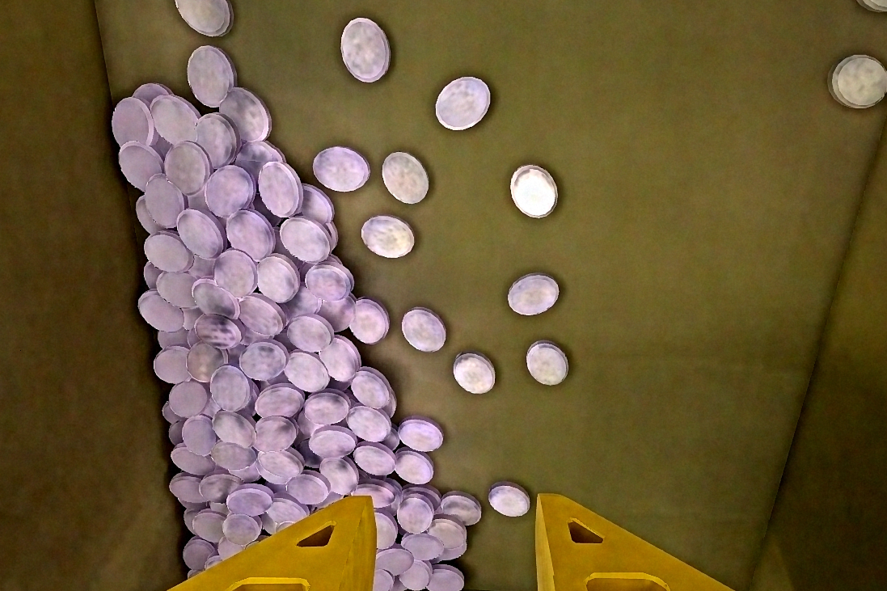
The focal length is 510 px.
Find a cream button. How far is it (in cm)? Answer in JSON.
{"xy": [843, 78], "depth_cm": 10.5}
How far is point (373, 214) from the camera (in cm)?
12.2
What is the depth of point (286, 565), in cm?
7.2
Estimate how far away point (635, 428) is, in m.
0.14
